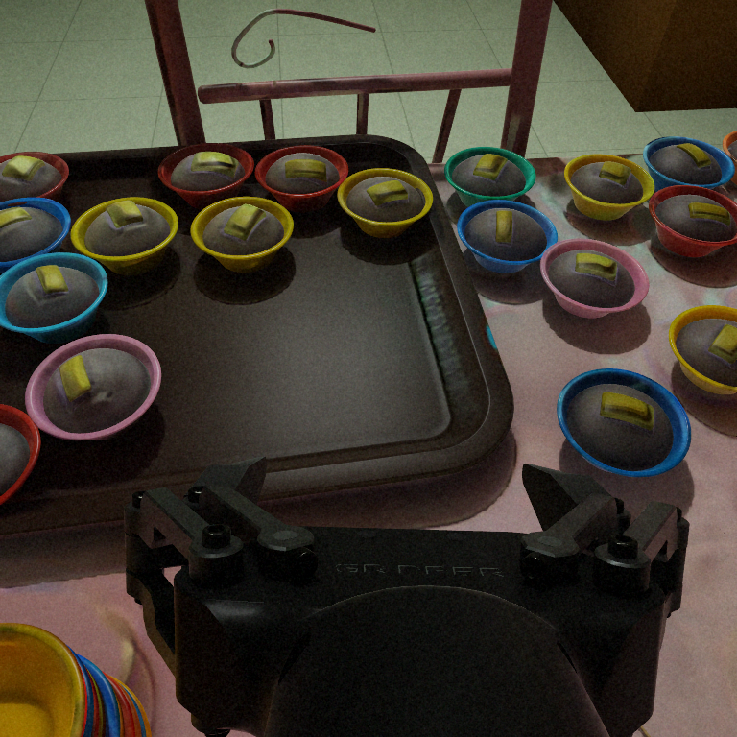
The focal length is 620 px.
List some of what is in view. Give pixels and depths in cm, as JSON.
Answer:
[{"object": "red container", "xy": [703, 226], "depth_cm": 48.5}, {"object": "light blue container", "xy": [29, 307], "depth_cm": 40.7}, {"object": "cupcake", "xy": [609, 408], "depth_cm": 36.7}, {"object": "yellow cup", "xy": [144, 242], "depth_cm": 45.7}, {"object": "pink cup", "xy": [125, 386], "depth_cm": 36.9}]

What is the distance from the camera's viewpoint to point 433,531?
142 mm

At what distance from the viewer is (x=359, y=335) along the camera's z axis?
0.442 meters

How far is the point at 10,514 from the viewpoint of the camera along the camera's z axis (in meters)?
0.328

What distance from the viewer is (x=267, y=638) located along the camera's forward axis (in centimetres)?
10.3

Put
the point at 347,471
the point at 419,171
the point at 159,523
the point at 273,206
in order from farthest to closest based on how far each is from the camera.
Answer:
the point at 419,171, the point at 273,206, the point at 347,471, the point at 159,523

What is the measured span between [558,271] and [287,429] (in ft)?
0.750

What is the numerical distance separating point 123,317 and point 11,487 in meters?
0.154

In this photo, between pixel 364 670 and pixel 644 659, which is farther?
pixel 644 659

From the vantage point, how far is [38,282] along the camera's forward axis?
1.354 feet

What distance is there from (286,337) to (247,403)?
61mm

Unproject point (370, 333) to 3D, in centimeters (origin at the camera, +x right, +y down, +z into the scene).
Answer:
(0.2, -2.5, 44.3)

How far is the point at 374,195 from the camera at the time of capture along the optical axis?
0.489 metres

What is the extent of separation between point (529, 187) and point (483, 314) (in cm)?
15.4

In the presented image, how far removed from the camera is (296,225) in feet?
1.698

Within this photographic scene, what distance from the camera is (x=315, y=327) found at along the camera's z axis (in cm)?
44.5

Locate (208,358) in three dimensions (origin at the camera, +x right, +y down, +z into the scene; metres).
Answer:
(-0.109, -0.007, 0.426)

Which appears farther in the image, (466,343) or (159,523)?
(466,343)
